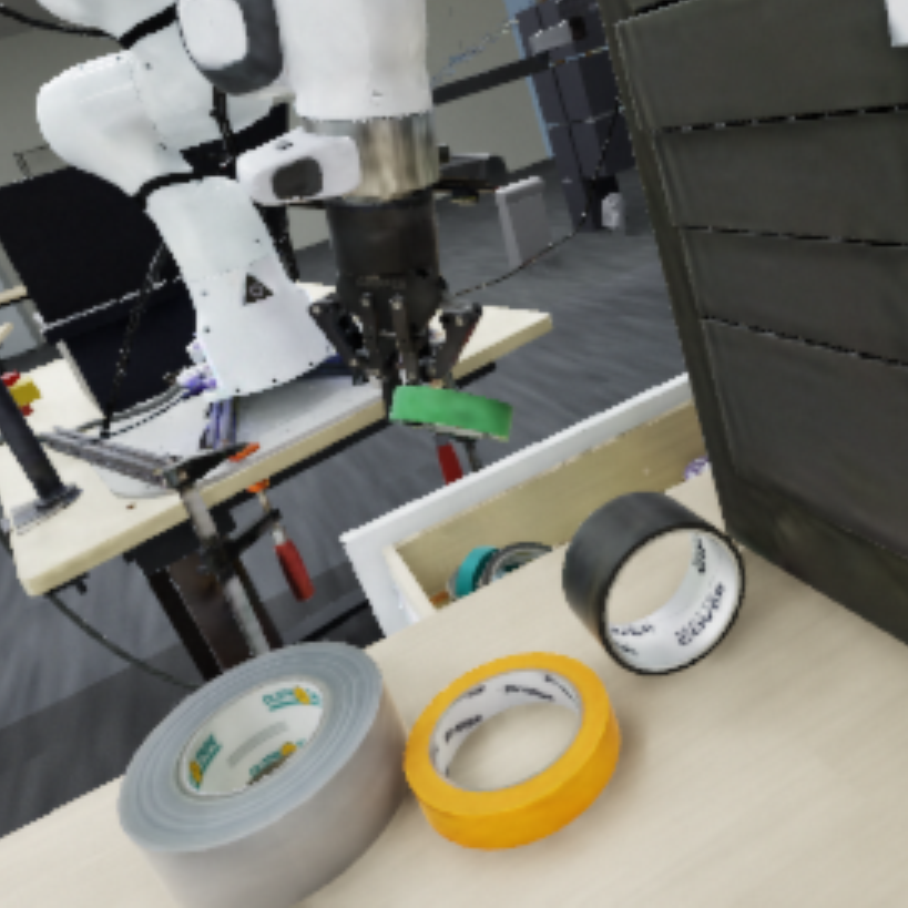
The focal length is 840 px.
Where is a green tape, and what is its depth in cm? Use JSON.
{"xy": [460, 417], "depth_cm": 59.7}
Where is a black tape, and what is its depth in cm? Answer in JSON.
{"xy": [696, 626], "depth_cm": 47.1}
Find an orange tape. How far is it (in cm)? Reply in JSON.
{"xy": [454, 713], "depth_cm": 45.0}
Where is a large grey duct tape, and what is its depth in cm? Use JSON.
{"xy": [344, 703], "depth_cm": 43.6}
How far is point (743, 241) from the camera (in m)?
0.394
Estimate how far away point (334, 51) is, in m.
0.496
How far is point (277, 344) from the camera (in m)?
1.003
